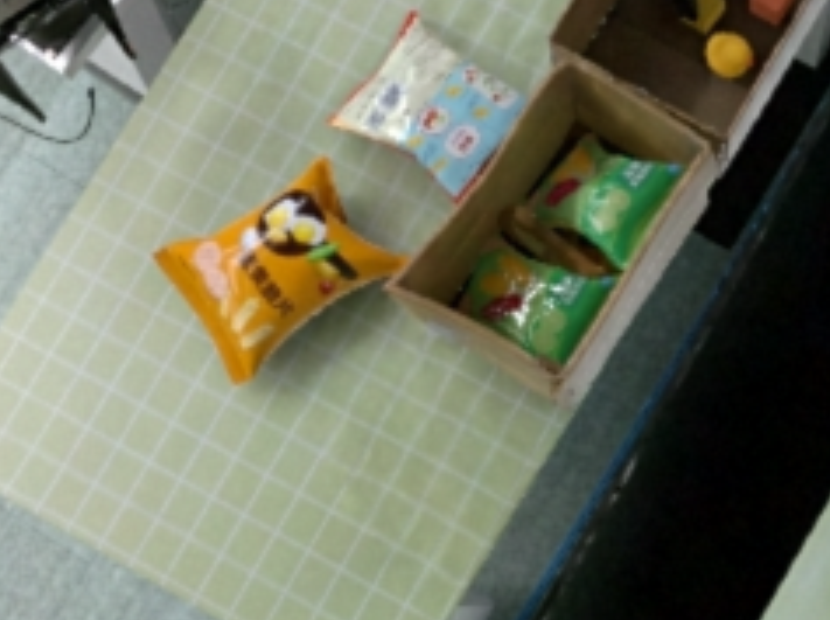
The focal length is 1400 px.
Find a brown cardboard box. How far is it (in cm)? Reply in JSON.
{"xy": [551, 120], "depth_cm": 145.0}
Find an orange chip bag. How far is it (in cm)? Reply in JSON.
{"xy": [243, 295], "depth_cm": 143.7}
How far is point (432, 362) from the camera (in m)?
1.50
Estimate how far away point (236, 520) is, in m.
1.48
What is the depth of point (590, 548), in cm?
217.1
